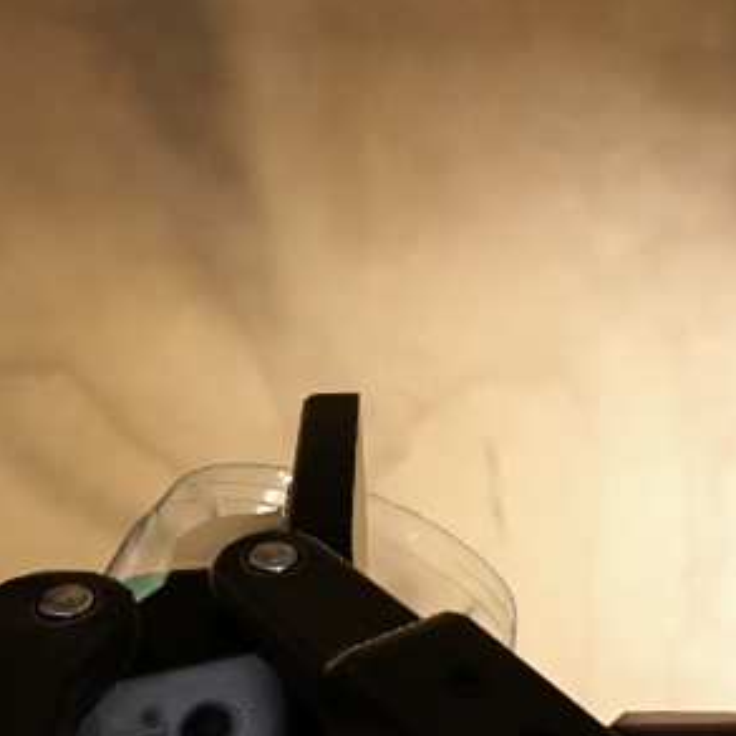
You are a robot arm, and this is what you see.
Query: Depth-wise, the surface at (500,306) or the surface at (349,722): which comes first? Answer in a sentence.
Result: In this photo, of the surface at (500,306) and the surface at (349,722), the one closer to the camera is the surface at (349,722).
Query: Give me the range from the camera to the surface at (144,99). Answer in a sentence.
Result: The photo places the surface at (144,99) at a depth of 6.9 in.
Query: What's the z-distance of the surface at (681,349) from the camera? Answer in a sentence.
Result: In this image, the depth of the surface at (681,349) is roughly 7.4 in.
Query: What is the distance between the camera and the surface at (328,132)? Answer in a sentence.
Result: Along the camera's viewing axis, the surface at (328,132) is 6.9 in out.
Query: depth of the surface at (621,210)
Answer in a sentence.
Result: The camera sees the surface at (621,210) at a depth of 7.0 in.
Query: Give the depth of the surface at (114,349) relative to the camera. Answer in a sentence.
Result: The surface at (114,349) sits 7.6 in from the camera.
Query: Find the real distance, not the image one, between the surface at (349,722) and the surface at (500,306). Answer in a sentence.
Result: The 3D distance between the surface at (349,722) and the surface at (500,306) comes to 3.9 in.
